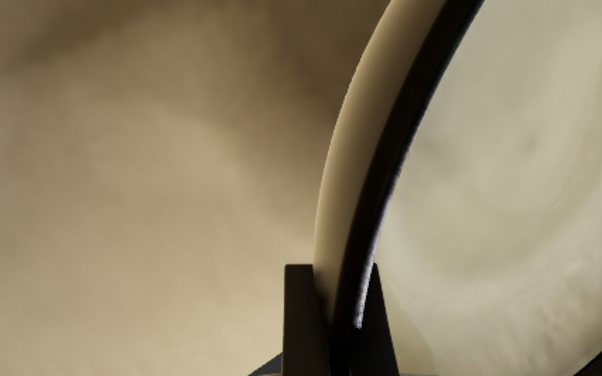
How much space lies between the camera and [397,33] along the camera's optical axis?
0.302ft

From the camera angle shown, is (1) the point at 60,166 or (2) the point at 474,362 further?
(2) the point at 474,362

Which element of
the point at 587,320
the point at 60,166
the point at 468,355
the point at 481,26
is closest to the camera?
the point at 481,26

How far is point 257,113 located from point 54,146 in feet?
0.207

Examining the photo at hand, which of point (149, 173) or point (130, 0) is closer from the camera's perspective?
point (130, 0)

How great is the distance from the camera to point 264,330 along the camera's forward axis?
0.816 feet

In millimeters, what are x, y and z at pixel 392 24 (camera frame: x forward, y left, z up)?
(97, -14, 26)

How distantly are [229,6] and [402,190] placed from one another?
0.073 metres

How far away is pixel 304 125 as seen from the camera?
0.211 meters

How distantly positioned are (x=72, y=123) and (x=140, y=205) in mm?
35

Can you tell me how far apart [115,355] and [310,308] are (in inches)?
5.24

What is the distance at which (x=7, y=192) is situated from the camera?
0.169m

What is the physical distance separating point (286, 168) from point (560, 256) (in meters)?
0.100

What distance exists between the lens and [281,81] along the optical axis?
0.650 feet

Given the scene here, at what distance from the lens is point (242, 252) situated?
22.3 cm

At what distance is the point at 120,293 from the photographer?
204 mm

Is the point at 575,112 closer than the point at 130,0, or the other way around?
the point at 130,0

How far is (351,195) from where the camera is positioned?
0.091 m

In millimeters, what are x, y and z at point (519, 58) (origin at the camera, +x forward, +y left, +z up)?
(162, -57, 34)

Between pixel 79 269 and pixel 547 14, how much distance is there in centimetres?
15.4

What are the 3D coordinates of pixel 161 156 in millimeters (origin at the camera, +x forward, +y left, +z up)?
(188, 43, 10)

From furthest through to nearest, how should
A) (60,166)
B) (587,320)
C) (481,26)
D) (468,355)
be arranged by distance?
(587,320) > (468,355) > (60,166) > (481,26)

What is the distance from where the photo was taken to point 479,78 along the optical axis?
157 mm
